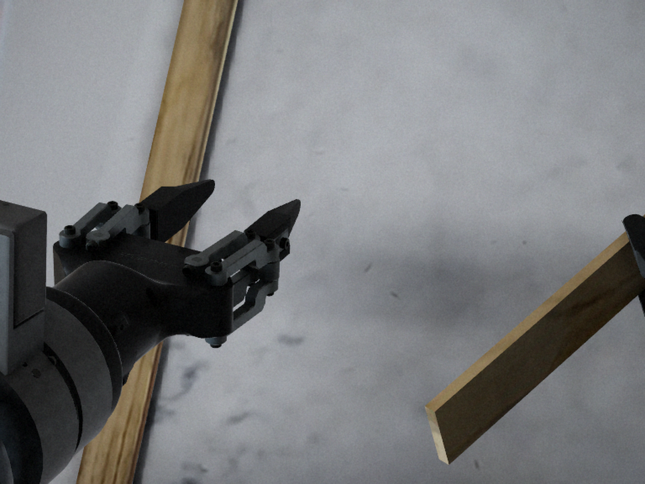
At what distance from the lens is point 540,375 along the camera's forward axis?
0.779 meters

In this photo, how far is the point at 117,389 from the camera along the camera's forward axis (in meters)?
0.788

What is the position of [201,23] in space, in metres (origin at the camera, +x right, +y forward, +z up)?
(-0.070, 1.087, 0.126)

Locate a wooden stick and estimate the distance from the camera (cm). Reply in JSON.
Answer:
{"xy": [523, 357], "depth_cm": 76.6}

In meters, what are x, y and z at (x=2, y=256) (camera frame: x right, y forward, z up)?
(-0.122, 0.713, -0.006)

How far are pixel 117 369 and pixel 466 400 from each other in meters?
0.148

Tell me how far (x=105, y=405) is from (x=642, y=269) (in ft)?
0.748

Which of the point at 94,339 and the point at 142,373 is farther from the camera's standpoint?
the point at 142,373

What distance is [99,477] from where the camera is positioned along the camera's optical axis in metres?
1.048

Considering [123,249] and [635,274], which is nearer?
[635,274]

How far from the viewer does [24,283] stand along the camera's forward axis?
2.385 feet

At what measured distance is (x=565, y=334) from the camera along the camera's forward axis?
78.1cm

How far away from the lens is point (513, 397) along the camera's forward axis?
771 millimetres

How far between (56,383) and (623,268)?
0.242 m

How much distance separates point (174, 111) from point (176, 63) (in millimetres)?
28

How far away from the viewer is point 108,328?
79.7cm

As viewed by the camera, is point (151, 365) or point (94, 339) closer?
point (94, 339)

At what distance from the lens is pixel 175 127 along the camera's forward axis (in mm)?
1078
